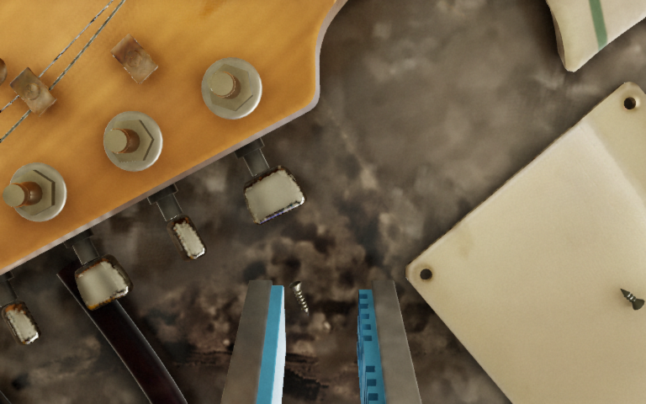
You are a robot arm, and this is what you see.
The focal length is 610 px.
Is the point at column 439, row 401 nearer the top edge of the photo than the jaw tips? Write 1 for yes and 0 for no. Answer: 0
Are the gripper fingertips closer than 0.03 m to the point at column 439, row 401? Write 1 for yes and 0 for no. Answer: 0
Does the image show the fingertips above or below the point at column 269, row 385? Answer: above
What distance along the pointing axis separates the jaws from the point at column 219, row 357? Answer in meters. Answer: 0.016
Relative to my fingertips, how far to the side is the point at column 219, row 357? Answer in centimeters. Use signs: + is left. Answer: 3.2
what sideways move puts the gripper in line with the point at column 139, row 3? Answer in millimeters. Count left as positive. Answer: 41
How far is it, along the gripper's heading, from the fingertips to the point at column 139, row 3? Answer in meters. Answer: 0.014
